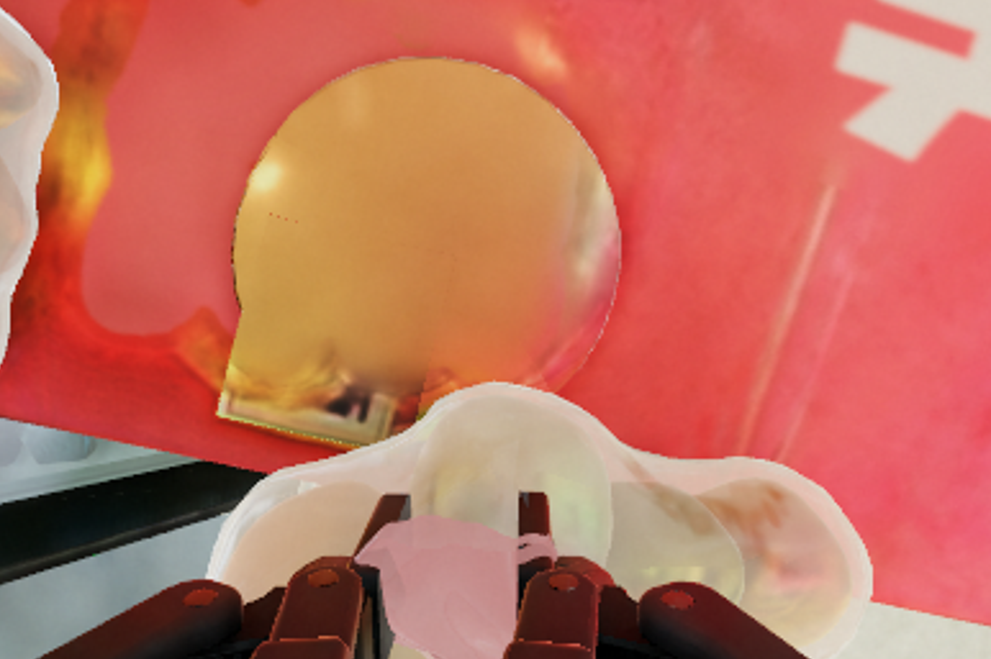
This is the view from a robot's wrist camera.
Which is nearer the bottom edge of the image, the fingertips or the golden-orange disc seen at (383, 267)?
The fingertips
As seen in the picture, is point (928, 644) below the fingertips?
Yes
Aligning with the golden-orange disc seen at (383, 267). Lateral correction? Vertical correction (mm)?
45 mm left; 47 mm up
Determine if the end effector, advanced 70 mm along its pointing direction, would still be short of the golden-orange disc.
Yes
